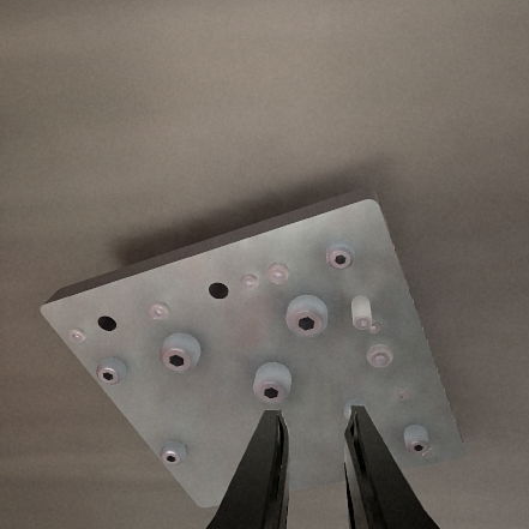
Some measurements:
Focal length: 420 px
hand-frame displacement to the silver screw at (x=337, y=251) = Right by 0.006m, up by 0.036m, forward by 0.028m.
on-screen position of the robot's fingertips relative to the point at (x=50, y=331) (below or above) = Below.
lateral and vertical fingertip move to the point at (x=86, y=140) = Left by 0.082m, up by 0.054m.
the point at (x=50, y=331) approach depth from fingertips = 0.080m.
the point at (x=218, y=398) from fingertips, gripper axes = Left by 0.034m, down by 0.029m, forward by 0.037m.
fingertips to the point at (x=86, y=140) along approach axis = 0.077m.
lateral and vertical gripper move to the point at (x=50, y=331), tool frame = Left by 0.120m, down by 0.035m.
